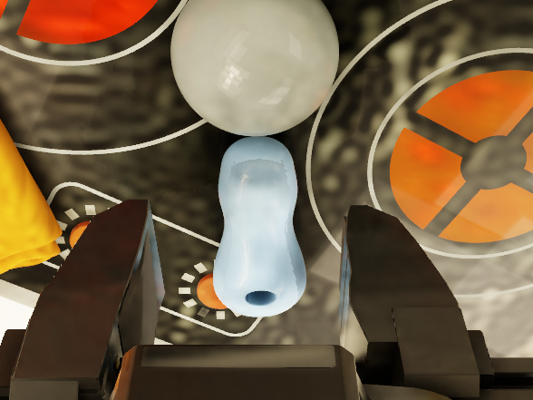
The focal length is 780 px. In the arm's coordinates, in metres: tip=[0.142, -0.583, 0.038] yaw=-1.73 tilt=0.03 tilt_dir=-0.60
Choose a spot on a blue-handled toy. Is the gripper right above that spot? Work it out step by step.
Blue-handled toy: at (246, 42)
Where the gripper would land: (247, 201)
Offset right in the picture ≈ 0.000 m
Offset up in the picture ≈ 0.038 m
Picture right, in the arm's axes = (cos(yaw), sin(yaw)) = (cos(-1.73), sin(-1.73)) = (-0.159, -0.987)
Picture up, in the arm's axes = (-sin(yaw), cos(yaw)) = (0.987, -0.159)
Move = offset right × picture right + offset up × picture up = 0.000 × (-0.159, -0.987) + 0.038 × (0.987, -0.159) = (0.038, -0.006) m
New position = tip + move = (0.142, -0.583) + (0.038, -0.006) = (0.180, -0.589) m
Length of the move = √(0.038² + (-0.006)²) = 0.038 m
Lined up (within 0.02 m)? 0.038 ≥ 0.02, so no
